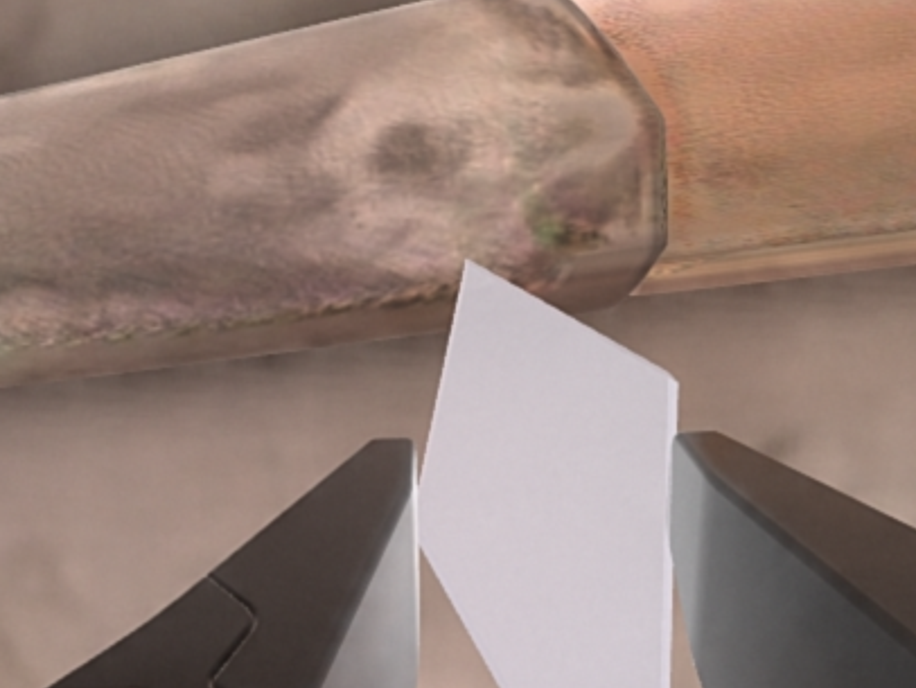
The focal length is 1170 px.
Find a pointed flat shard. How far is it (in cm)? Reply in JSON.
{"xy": [529, 488], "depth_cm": 10.8}
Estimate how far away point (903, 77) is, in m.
0.129
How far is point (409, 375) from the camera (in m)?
0.176
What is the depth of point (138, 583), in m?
0.186
